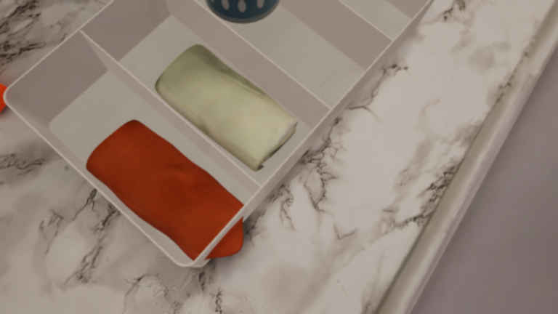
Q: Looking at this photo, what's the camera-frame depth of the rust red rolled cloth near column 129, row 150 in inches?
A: 11
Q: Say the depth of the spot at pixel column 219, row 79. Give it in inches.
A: 12
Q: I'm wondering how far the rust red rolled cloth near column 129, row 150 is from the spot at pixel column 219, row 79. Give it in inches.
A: 3
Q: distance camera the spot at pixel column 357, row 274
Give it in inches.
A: 12
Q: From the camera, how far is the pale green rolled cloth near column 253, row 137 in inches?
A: 12
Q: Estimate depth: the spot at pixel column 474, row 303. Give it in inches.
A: 9
